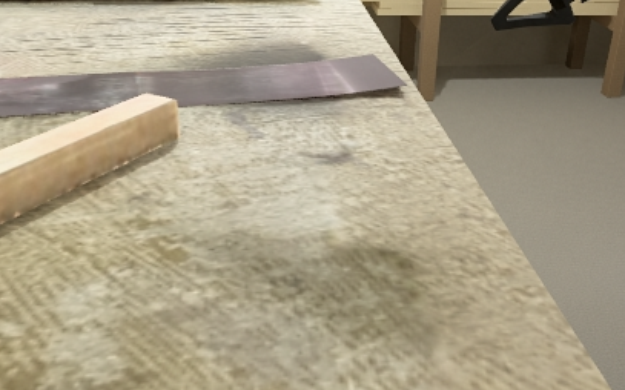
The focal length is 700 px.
The purple sandpaper strip at pixel (340, 74) lies at roughly 0.6 metres from the camera.
The camera is separated from the spot at (590, 300) by 1.6 metres.
The range from the camera to the spot at (613, 350) is 1.4 metres.
Out of the spot at (433, 37) and the spot at (527, 224), the one further from the camera is the spot at (433, 37).
In this photo, of the spot at (548, 267) and the spot at (300, 79), the more distant one is the spot at (548, 267).
Measured point to point, the spot at (527, 224) and the spot at (590, 300) are 0.4 metres apart.
A straight line from the purple sandpaper strip at pixel (340, 74) to the spot at (613, 350) would be 1.1 metres long.
The camera sees the spot at (36, 77) at a depth of 0.6 metres.
